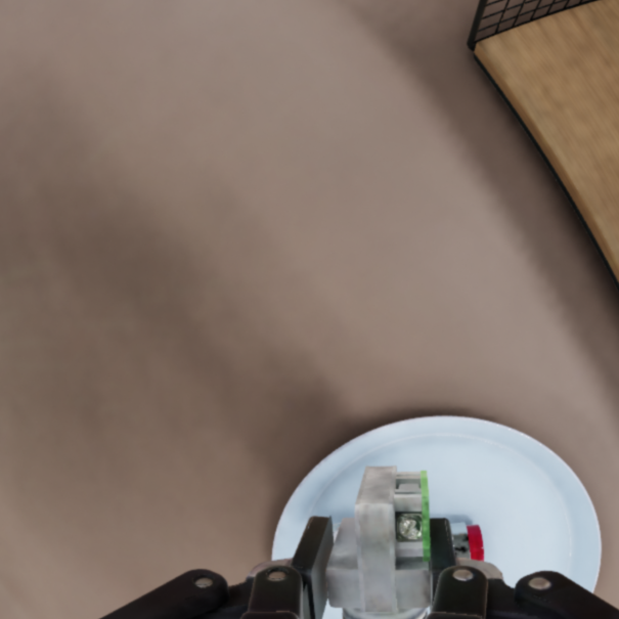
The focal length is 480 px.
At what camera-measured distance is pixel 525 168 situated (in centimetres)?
23.4

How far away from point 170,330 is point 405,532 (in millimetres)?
189

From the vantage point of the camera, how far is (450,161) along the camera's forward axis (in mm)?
241

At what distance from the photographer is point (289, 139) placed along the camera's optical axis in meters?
0.26

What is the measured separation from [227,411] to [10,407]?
0.17 m

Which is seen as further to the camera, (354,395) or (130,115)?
(130,115)

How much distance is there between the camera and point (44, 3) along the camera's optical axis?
300 millimetres

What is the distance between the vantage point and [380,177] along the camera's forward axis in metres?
0.25

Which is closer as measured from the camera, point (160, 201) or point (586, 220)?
point (586, 220)

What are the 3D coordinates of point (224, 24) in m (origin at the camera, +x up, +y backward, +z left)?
(0.181, -0.268, 0.062)

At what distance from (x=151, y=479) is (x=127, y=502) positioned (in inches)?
1.09

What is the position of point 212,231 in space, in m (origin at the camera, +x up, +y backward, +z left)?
(0.044, -0.264, 0.055)

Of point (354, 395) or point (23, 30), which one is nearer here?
point (354, 395)

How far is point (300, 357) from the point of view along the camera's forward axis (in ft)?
0.83

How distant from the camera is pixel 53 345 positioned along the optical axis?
284mm

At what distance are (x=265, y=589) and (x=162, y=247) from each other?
0.21m

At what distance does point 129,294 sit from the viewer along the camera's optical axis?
10.77 inches
